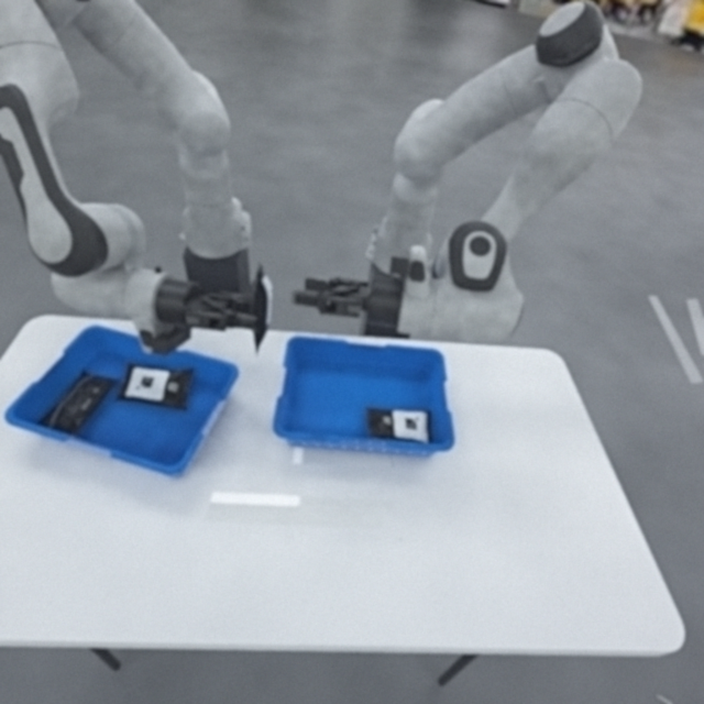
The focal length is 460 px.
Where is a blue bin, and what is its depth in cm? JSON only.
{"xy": [314, 388], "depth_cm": 95.0}
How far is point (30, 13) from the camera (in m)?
0.64
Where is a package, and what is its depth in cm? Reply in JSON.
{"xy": [261, 312], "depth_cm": 70.2}
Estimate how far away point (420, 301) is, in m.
0.67
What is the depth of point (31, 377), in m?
0.90
